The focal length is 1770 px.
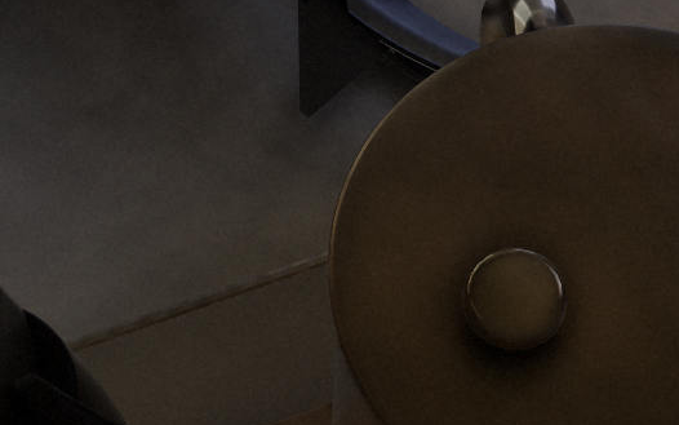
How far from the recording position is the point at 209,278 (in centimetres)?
53.0

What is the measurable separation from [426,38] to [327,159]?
50 millimetres

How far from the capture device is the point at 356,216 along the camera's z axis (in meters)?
0.322

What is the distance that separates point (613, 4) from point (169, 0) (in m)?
0.145

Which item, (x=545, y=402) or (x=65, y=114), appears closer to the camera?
(x=545, y=402)

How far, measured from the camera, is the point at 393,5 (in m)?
0.542

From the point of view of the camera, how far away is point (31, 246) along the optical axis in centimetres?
53.6

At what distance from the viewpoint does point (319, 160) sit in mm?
550

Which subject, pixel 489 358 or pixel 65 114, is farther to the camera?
pixel 65 114

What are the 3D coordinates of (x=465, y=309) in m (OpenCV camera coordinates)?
(0.021, 0.016, 0.300)

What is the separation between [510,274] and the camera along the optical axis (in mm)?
299

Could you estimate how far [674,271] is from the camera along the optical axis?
1.020ft

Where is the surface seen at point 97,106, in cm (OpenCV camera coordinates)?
(-7.7, -3.4, 56.1)

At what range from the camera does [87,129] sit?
0.556 meters

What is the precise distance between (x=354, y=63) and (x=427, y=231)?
0.230 m

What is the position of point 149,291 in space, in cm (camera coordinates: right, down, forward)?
(-5.7, 2.4, 52.9)

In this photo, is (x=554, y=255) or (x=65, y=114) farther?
(x=65, y=114)

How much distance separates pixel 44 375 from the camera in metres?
0.312

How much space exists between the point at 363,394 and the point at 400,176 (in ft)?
0.138

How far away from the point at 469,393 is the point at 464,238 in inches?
1.14

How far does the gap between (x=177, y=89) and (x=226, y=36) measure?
25 millimetres
